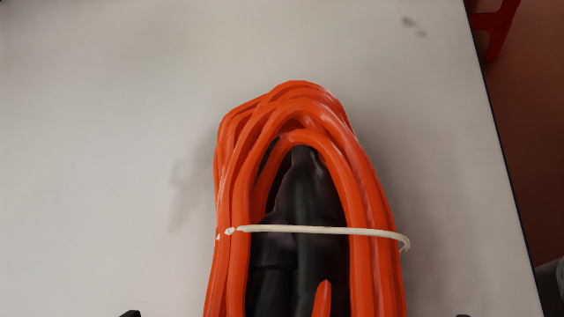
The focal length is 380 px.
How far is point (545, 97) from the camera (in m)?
1.100
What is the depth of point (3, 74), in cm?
22.3
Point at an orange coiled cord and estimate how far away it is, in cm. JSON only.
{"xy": [333, 217], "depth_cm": 13.6}
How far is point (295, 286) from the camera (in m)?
0.127
